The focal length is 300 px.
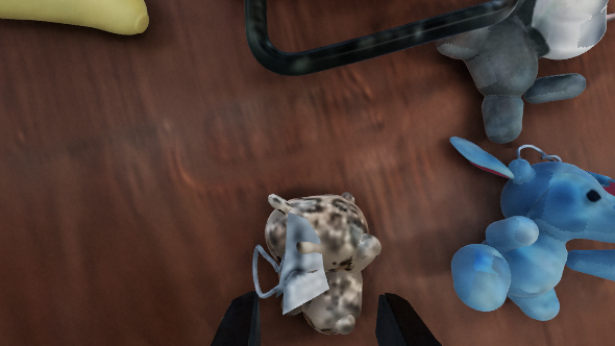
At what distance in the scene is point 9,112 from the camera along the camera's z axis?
0.502 feet

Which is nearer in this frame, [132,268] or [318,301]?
[318,301]

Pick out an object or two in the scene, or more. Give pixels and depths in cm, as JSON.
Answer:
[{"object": "plush leopard", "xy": [319, 225], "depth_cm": 12.0}, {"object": "blue elephant plush toy", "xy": [565, 207], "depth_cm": 11.9}]

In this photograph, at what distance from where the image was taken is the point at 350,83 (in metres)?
0.15

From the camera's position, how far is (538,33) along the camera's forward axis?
0.13 metres

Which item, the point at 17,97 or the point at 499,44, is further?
the point at 17,97

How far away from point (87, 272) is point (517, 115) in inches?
8.78

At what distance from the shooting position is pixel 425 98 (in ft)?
0.51

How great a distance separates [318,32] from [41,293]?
19.6 cm

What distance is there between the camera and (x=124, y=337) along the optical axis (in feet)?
0.50

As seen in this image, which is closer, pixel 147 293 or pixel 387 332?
pixel 387 332

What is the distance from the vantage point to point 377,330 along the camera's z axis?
0.425ft

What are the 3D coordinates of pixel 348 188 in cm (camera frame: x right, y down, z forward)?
(2.1, 0.8, 15.3)

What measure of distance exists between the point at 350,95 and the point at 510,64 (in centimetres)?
7.0

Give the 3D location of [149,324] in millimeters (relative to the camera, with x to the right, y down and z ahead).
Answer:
(-82, 79, 151)

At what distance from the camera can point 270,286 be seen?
0.15 metres

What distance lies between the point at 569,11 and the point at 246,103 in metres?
0.14

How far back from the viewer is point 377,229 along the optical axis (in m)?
0.15
